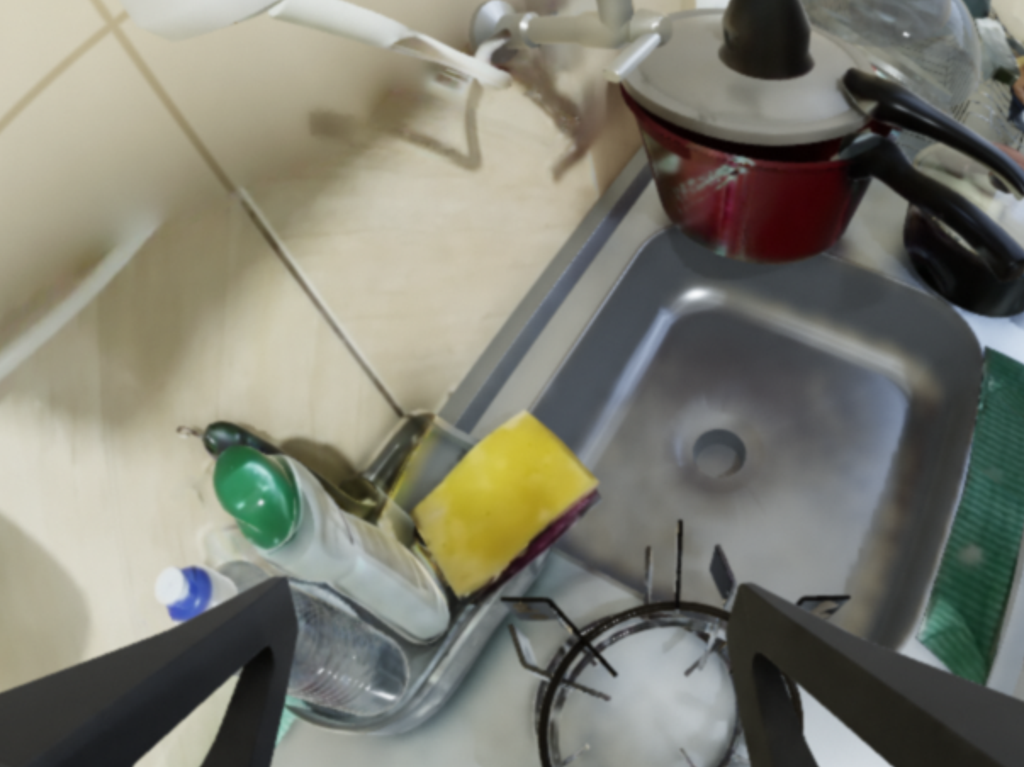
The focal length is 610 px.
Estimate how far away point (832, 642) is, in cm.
7.9
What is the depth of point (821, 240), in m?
0.495
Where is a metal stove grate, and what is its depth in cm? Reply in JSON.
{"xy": [734, 742], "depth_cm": 36.3}
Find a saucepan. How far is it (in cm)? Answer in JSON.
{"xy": [928, 248], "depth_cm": 45.0}
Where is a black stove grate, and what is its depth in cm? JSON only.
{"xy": [528, 611], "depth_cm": 33.7}
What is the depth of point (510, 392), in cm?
55.6
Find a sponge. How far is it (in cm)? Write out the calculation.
Position in the image: (500, 508)
Endpoints: (436, 564), (566, 447)
Size in pixels = sqrt((566 - 436)**2 + (564 - 447)**2) = 175 px
Actual size ~ 12.0 cm
Depth = focal length * actual size / size in pixels = 610 * 12.0 / 175 = 41.8 cm
